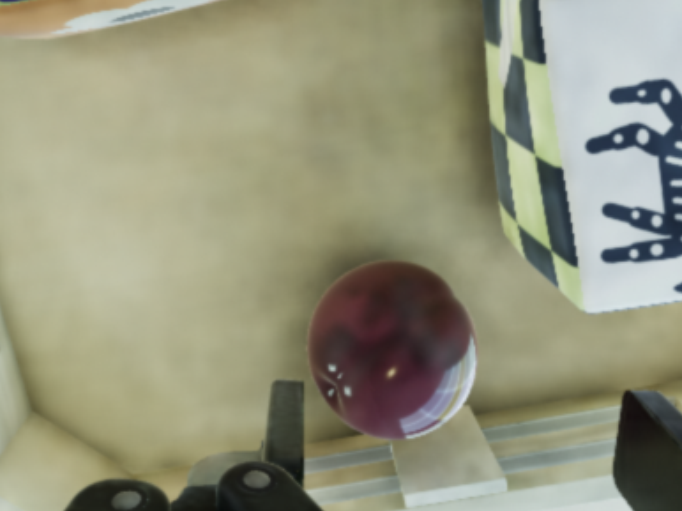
Input: Along the viewing direction, how far away is the dark plum seen at x=412, y=320?
Output: 8.9 in
Input: What's the distance to pixel x=509, y=283 from the camera position?
Output: 10.8 in
Input: Please tell me whether pixel x=615, y=460 or pixel x=128, y=449 is farther from the camera.
Output: pixel x=128, y=449
Input: Find the distance between pixel x=195, y=340 and the camera.
Output: 10.7 in
Input: Work out how far pixel x=387, y=91 is from pixel x=212, y=29.
Output: 2.3 in
Input: Straight-line distance, pixel x=645, y=377 to the dark plum seen at x=412, y=320?
Output: 4.2 in
Input: How far from the camera would you say pixel x=645, y=377 is?
Output: 11.3 in
